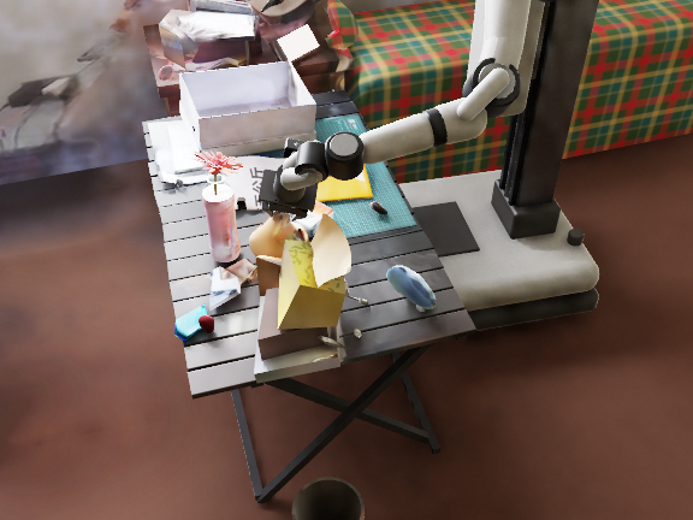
From where the picture was taken, the yellow package at x=324, y=284 is about 1.32 m away.
The distance from the camera to the small white packet at x=227, y=287 is 1.51 m.
Out of the flat grey slab at x=311, y=359 and the white open box at x=229, y=120, closest to the camera is the flat grey slab.
Measured from the camera, the farther of point x=412, y=78 and the pink bottle at x=213, y=196 is point x=412, y=78.
The estimated distance from the small white packet at x=227, y=287 to the pink bottle at x=213, y=196 is 0.18 m.
Point x=430, y=59 appears at a camera distance of 2.23 m.
The z-distance from the camera to the grey-brown rectangular block at x=276, y=343 is 1.35 m.
